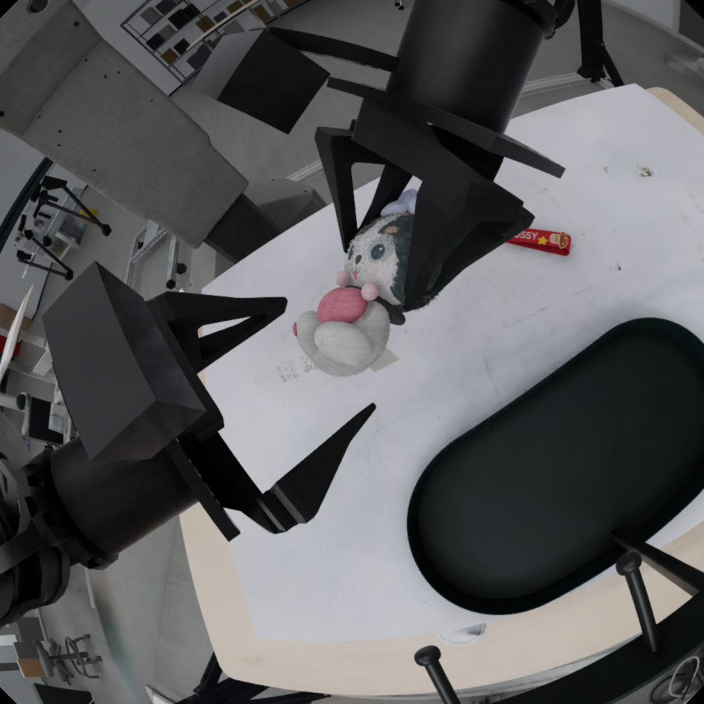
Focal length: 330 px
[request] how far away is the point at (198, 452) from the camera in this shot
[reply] 0.156 m
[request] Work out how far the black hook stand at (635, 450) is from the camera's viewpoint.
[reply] 0.193 m
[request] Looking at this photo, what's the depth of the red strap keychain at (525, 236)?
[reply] 0.277 m
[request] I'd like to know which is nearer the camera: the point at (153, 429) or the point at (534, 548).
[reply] the point at (153, 429)
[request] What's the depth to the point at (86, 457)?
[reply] 0.101 m
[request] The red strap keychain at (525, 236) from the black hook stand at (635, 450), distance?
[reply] 0.216 m
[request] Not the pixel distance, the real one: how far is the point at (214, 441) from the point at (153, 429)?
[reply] 0.107 m
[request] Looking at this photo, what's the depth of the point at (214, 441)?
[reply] 0.161 m
